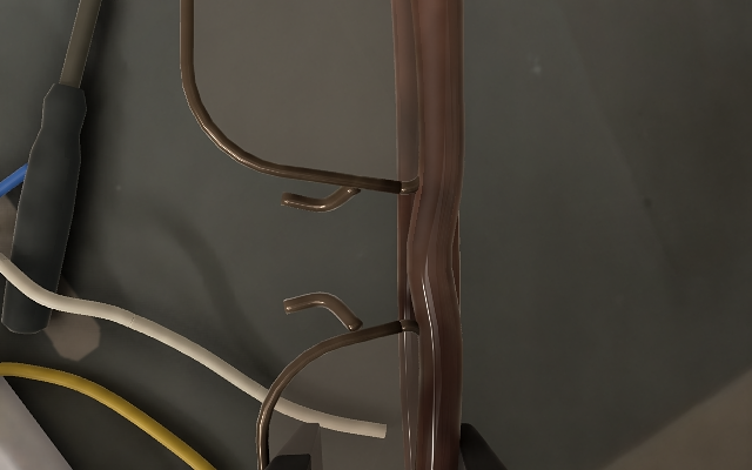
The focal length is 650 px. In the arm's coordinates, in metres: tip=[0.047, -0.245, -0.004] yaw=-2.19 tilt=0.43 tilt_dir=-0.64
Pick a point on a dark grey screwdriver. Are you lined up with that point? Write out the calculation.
Dark grey screwdriver: at (64, 162)
Going straight down, the gripper lands at: (384, 365)
Gap right in the image ≈ -0.081 m
Gap up in the image ≈ 0.053 m
Image right, in the arm's axes = (cos(yaw), sin(yaw)) = (cos(-2.19), sin(-2.19)) = (-0.580, -0.814)
Image up, in the arm's axes = (-sin(yaw), cos(yaw)) = (0.814, -0.580)
Move = gap right × image right + gap up × image up = -0.081 × (-0.580, -0.814) + 0.053 × (0.814, -0.580) = (0.090, 0.035) m
Goal = tip + move = (0.047, -0.245) + (0.090, 0.035) = (0.137, -0.210) m
Length of the move = √(0.090² + 0.035²) = 0.097 m
Lined up (within 0.02 m)? 0.097 ≥ 0.02, so no
